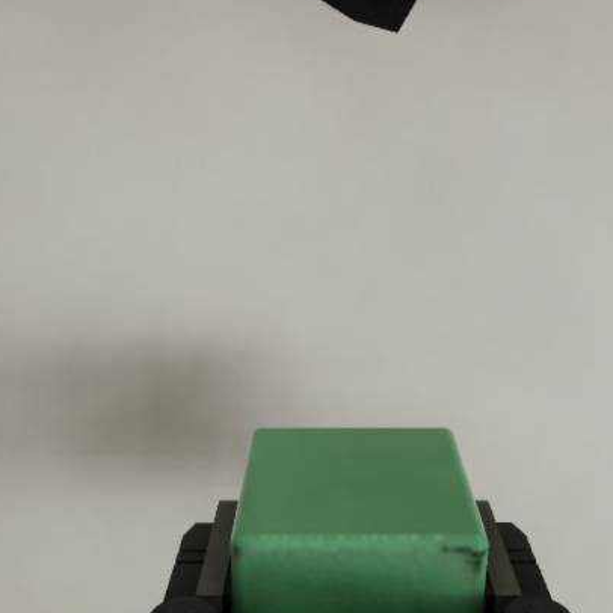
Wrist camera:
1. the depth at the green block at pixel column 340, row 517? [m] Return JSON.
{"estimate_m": 0.152}
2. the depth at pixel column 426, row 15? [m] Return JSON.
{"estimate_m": 0.217}
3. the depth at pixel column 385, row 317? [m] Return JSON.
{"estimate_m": 0.242}
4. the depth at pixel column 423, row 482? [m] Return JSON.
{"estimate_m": 0.164}
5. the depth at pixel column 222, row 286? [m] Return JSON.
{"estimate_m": 0.241}
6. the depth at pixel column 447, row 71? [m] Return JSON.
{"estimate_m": 0.221}
